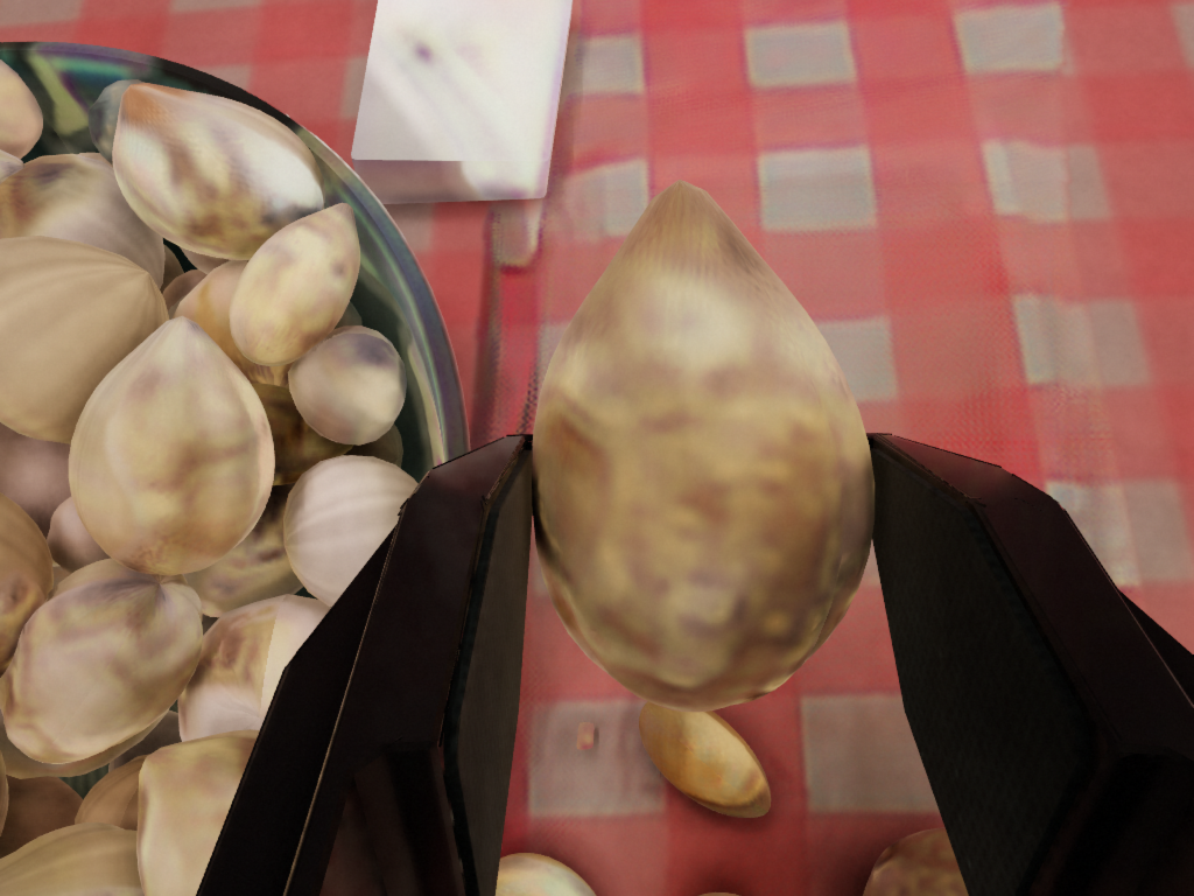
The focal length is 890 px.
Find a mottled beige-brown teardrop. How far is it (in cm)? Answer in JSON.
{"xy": [667, 488], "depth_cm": 8.7}
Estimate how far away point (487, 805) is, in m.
0.072
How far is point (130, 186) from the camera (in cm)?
19.0
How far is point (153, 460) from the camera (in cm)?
15.4
